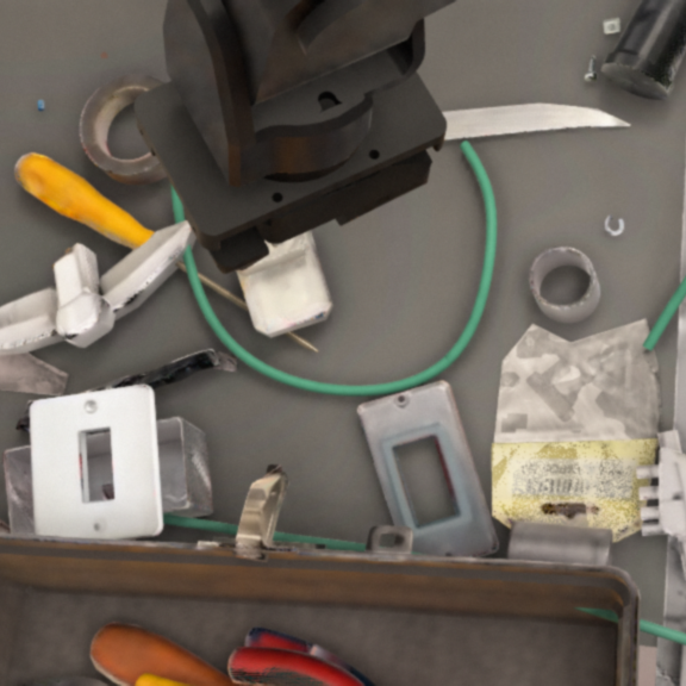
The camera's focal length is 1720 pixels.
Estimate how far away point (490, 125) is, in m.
0.881
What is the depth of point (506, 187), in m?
0.876
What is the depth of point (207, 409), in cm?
89.0
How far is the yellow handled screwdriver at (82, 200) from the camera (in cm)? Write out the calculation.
True span ~ 2.0 cm
Edge pixels: (71, 218), (92, 187)
Span in the image = sqrt((92 - 71)**2 + (218 - 187)**2) = 37 px
Distance = focal length * true span / span in the image = 1720 * 2.0 / 37 = 93.0 cm
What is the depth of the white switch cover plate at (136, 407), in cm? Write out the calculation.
True span ~ 6.6 cm
Edge pixels: (32, 469), (158, 460)
Span in the image = sqrt((158 - 32)**2 + (469 - 460)**2) = 126 px
Distance = focal length * true span / span in the image = 1720 * 6.6 / 126 = 90.1 cm
